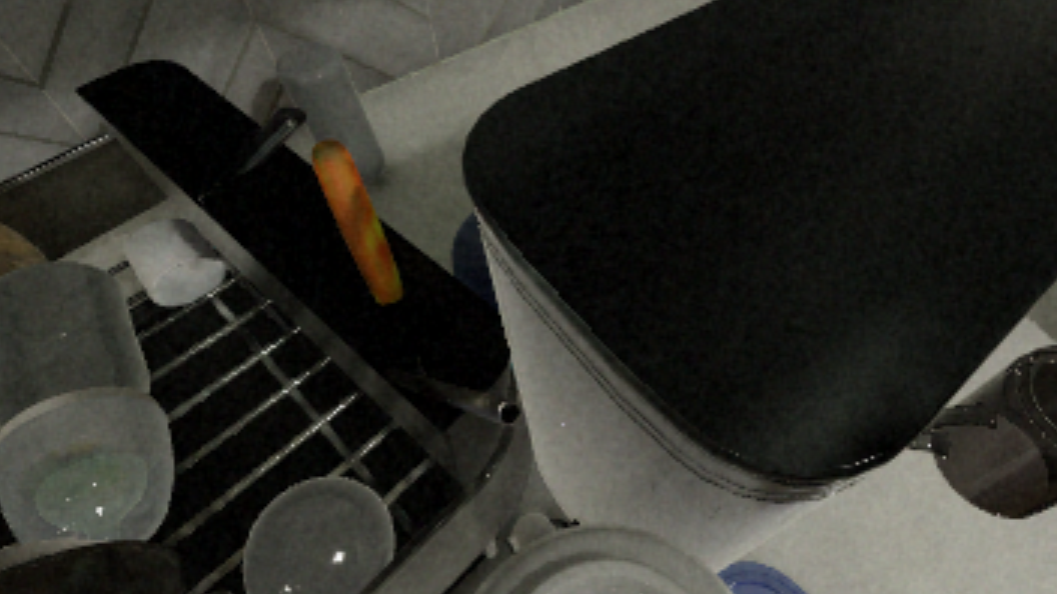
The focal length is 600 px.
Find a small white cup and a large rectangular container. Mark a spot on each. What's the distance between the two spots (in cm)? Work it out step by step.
Small white cup: at (181, 250), depth ~ 34.7 cm
Large rectangular container: at (890, 220), depth ~ 15.1 cm
Difference in the image plane ~ 30.9 cm
Depth difference = 34.7 - 15.1 = 19.6 cm
Distance = sqrt(difference in the image plane**2 + depth difference**2) = sqrt(30.9**2 + 19.6**2) = 36.6 cm
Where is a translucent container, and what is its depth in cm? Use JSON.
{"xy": [52, 397], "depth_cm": 26.6}
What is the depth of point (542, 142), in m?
0.167
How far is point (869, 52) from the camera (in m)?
0.194
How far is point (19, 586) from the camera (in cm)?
23.1
